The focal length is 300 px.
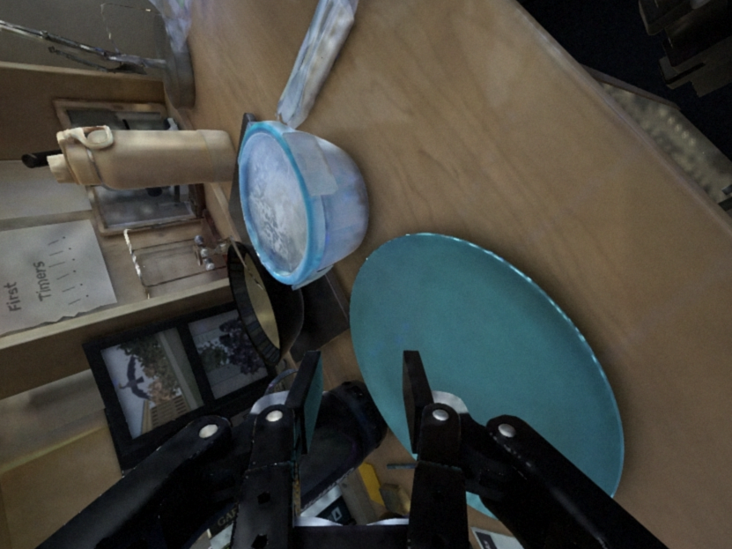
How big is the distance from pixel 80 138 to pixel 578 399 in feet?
2.18

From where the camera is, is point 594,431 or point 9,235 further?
point 9,235

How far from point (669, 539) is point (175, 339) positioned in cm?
69.0

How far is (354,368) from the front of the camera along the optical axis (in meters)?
0.44

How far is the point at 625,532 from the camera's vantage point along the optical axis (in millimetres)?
62

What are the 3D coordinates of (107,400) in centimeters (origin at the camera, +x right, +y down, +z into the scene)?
(-43.8, 21.4, 52.6)

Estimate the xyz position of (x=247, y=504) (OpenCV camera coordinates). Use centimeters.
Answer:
(-2.5, 4.9, 6.5)

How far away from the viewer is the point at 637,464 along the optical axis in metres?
0.18

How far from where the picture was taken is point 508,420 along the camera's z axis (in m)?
0.09

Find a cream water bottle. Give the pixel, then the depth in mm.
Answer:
(184, 161), 524 mm

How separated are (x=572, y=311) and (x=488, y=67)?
0.538 ft

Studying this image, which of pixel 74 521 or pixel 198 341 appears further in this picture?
pixel 198 341

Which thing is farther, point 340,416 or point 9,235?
point 9,235

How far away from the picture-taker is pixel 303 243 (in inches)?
11.69

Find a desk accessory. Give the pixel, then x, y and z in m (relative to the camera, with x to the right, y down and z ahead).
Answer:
(208, 234), at (-0.408, -0.104, 0.796)

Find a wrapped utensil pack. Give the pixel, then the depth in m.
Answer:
(299, 90), 0.340 m

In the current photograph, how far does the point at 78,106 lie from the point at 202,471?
100.9 cm

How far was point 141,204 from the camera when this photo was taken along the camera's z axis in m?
0.83

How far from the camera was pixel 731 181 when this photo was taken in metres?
0.39

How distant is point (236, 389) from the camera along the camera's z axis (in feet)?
2.12
